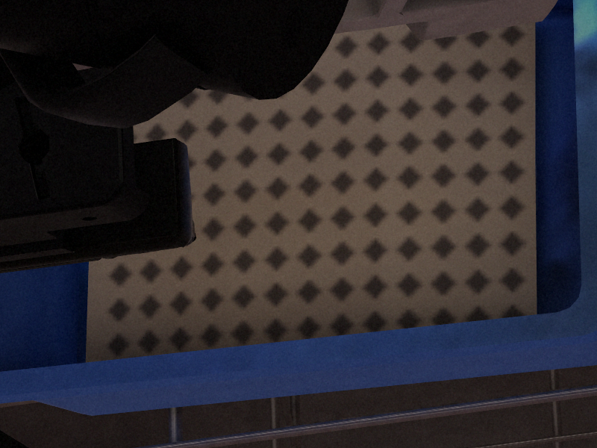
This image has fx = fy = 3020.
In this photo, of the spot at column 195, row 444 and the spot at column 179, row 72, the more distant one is the spot at column 195, row 444.
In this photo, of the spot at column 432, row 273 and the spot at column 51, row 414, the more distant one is the spot at column 51, row 414.
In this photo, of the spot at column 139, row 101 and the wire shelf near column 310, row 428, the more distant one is the wire shelf near column 310, row 428.
